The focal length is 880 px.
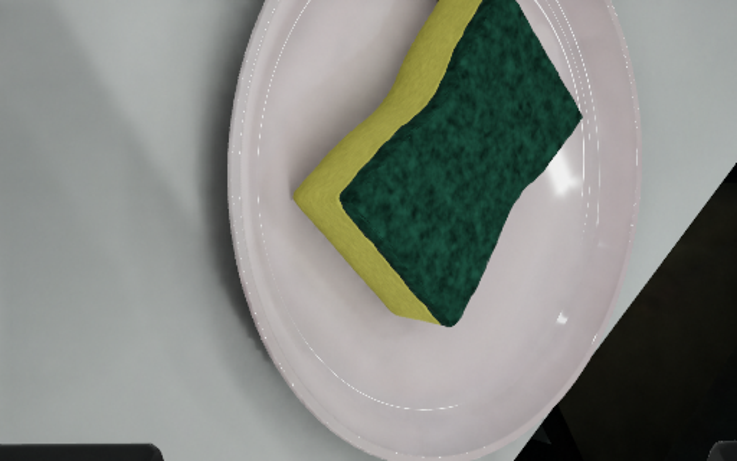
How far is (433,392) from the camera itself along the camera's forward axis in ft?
0.959

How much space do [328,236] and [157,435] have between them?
0.234 feet

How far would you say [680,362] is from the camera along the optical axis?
3.607ft

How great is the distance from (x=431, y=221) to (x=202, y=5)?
8.4 centimetres

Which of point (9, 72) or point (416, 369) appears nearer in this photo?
point (9, 72)

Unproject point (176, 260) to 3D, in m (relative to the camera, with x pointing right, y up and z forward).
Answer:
(-0.050, -0.008, 0.230)

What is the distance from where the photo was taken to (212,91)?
0.234 metres

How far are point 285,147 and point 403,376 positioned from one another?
86mm

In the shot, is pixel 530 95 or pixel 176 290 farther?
pixel 530 95

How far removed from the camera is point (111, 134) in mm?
216

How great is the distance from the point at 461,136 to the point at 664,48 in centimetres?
16.7

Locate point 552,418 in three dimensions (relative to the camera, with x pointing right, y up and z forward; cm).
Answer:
(28.3, -28.9, 135.7)

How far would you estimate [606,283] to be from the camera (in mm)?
337

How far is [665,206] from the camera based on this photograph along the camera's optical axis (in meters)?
0.386

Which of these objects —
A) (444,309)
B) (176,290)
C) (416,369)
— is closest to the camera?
(176,290)

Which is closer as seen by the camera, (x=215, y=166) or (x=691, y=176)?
(x=215, y=166)

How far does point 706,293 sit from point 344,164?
851 millimetres

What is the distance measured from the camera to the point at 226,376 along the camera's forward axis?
24.3 centimetres

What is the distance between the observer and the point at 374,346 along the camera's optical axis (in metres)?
0.273

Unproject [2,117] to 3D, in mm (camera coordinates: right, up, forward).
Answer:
(-83, 25, 199)

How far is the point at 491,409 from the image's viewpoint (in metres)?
0.305

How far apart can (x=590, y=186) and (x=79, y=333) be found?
8.10 inches

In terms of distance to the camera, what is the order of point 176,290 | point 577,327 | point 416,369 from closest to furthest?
point 176,290 → point 416,369 → point 577,327
